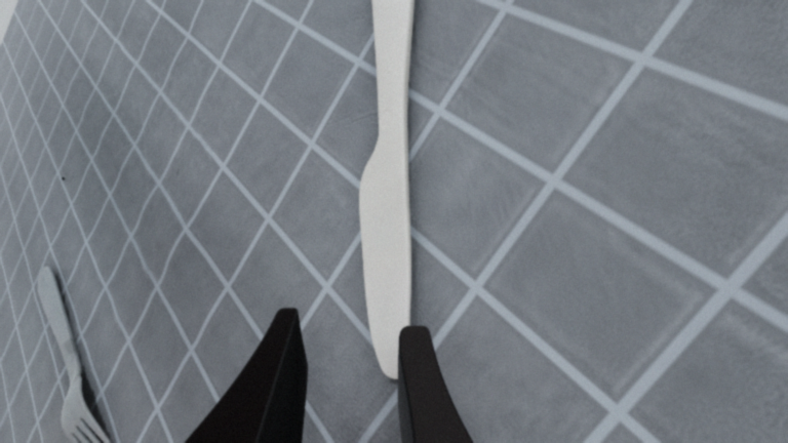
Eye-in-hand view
**Ignoring left-right and up-down, how far ahead of the fingers along the tool axis is the white plastic knife?
1. 33 millimeters
2. 200 millimeters
3. 60 millimeters
4. 109 millimeters**
3. 60 millimeters

**The grey green fork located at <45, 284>: nearer than 600 millimeters to the end effector's fingertips?
1. No
2. Yes**
2. Yes

**How far is point <644, 24> from where the fingertips are?
1. 202 millimeters
2. 111 millimeters**
2. 111 millimeters

**Along the approach axis, how far is point <370, 329> ahead of the jaws?
1. 48 millimeters
2. 28 millimeters
3. 83 millimeters
4. 16 millimeters**
2. 28 millimeters

**Along the approach direction, how far is point <217, 10> past the fingertips?
1. 194 millimeters
2. 320 millimeters**
1. 194 millimeters

**How far to the left or right of where the gripper is pointing is the white plastic knife?**
8 millimeters to the right

